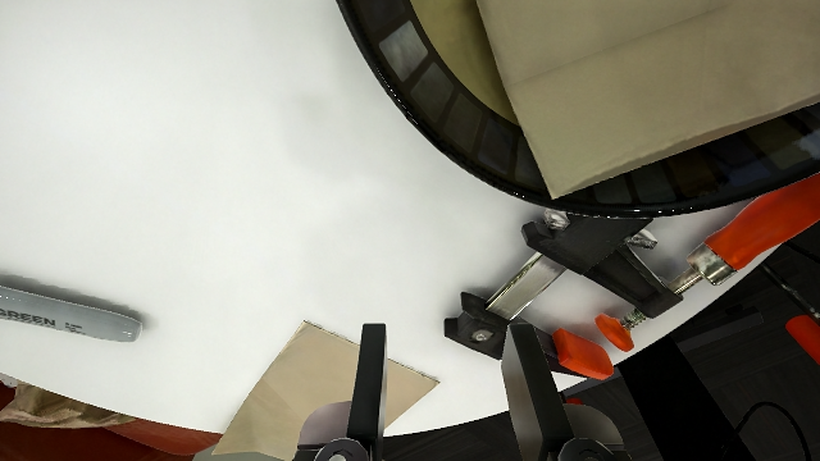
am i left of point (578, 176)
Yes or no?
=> Yes
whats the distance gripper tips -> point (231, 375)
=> Roughly 21.9 cm
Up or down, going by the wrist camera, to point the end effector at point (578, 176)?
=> Up
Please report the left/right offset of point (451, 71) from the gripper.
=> Right 0.2 cm
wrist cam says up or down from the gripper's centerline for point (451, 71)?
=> Up
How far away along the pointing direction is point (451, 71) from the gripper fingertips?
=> Roughly 5.0 cm
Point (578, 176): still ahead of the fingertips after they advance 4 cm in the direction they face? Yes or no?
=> No
